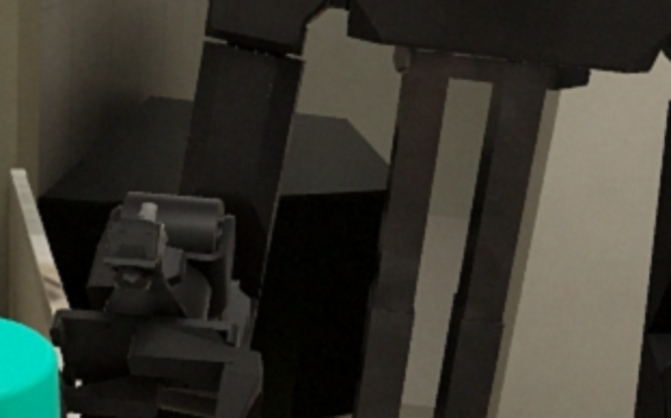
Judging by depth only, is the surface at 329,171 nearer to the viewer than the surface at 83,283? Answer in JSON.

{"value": false}

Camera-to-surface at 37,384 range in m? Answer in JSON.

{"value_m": 0.28}

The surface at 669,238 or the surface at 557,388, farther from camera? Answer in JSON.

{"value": "surface at 557,388"}

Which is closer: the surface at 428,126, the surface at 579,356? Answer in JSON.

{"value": "surface at 428,126"}

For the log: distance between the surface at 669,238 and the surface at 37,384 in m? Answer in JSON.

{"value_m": 0.72}

